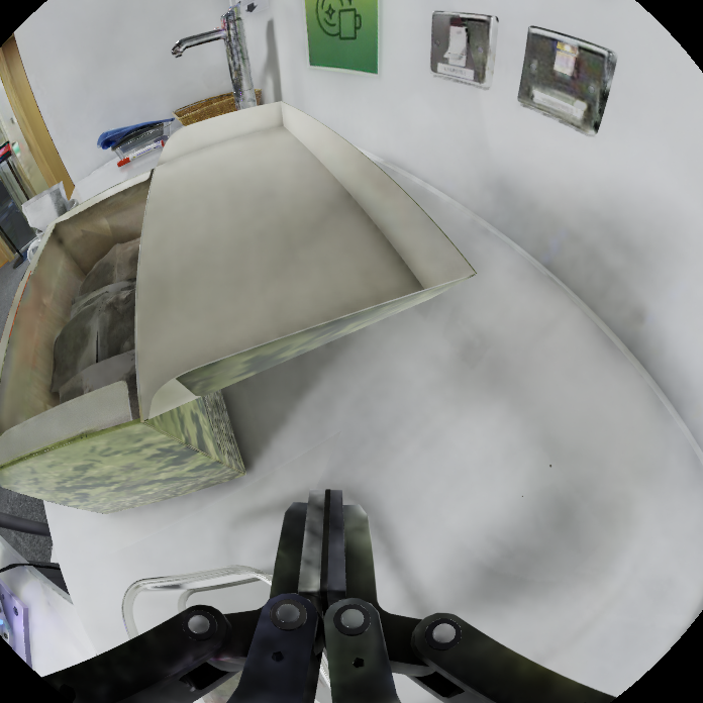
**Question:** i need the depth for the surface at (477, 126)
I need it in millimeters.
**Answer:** roughly 263 mm

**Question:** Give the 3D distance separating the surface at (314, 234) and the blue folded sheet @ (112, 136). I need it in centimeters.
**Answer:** roughly 79.4 cm

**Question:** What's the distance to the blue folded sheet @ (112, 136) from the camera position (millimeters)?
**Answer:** roughly 466 mm

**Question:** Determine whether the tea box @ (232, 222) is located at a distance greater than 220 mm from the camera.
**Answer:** no

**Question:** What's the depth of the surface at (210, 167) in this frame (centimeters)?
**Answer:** roughly 19.4 cm

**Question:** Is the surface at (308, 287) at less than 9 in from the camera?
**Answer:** yes

